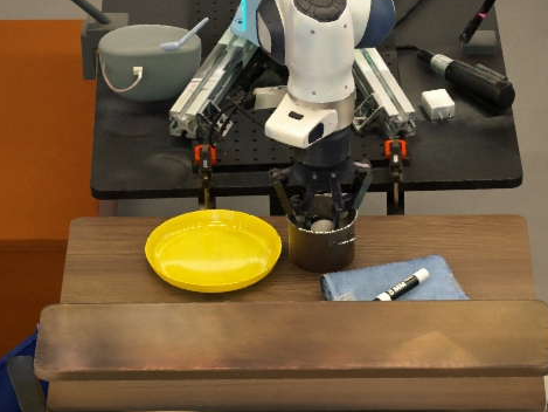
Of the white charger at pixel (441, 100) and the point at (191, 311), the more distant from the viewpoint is the white charger at pixel (441, 100).
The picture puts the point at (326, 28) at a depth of 3.72 m.
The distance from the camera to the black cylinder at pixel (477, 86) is 4.20 m.
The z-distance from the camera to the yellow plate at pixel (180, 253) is 3.96 m.
